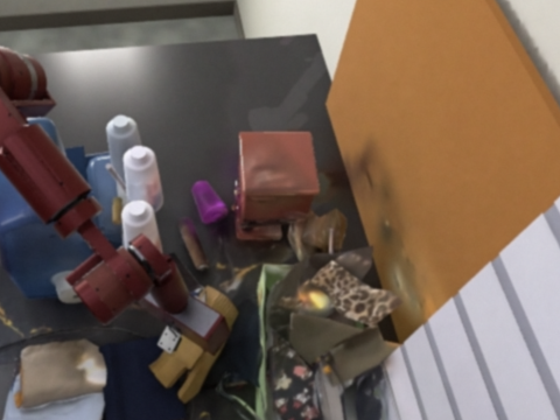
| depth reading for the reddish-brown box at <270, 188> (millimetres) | 893 |
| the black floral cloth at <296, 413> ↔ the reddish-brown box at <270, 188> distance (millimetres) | 369 |
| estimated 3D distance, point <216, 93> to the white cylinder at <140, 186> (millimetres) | 555 |
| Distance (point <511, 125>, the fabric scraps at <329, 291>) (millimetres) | 359 |
